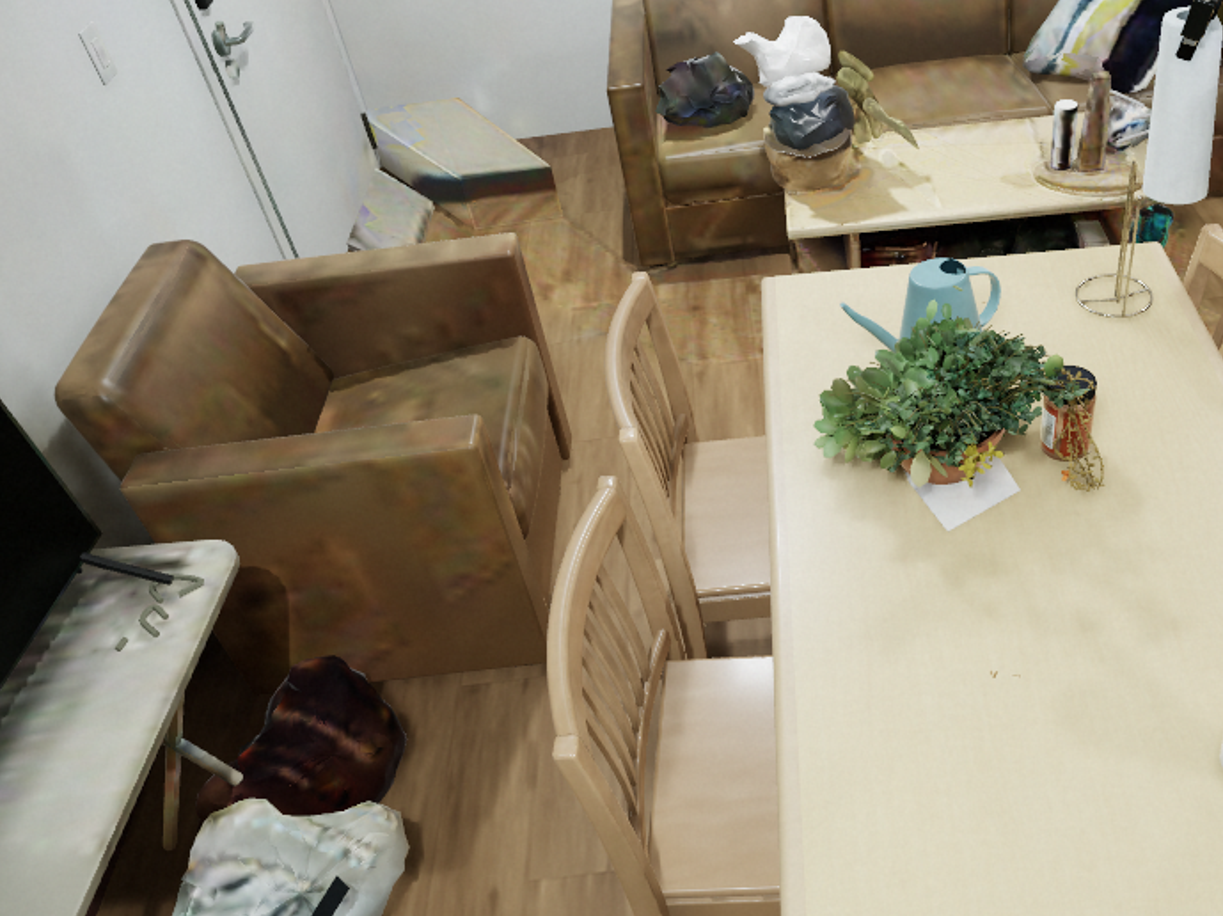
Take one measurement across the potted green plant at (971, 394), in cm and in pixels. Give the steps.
True size ≈ 35.4 cm
Opposite edges: (832, 390), (1078, 398)
Apparent size = √((1078 - 832)² + (398 - 390)²) = 246 px
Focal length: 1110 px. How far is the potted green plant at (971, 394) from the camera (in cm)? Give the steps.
Distance from the camera = focal length · true size / apparent size = 1110 · 35.4 / 246 = 159.7 cm
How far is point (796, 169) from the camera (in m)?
3.009
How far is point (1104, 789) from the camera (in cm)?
128.0
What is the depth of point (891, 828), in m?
1.271
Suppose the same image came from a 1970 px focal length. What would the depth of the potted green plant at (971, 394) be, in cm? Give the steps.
Distance from the camera = focal length · true size / apparent size = 1970 · 35.4 / 246 = 283.5 cm
